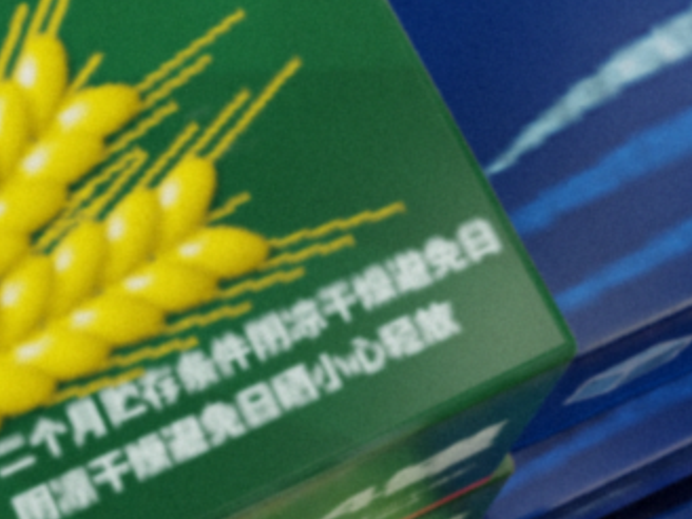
**What distance separates point x=114, y=79 from the camera? (in meters)**
0.301

**depth of point x=570, y=110
(in meters)**
0.449

**Less than 0.2 m from the camera: is that where point x=325, y=448 is? Reply YES or NO.**
NO

**Given point x=186, y=218 and point x=690, y=7, return the one closer to the camera.**
point x=186, y=218

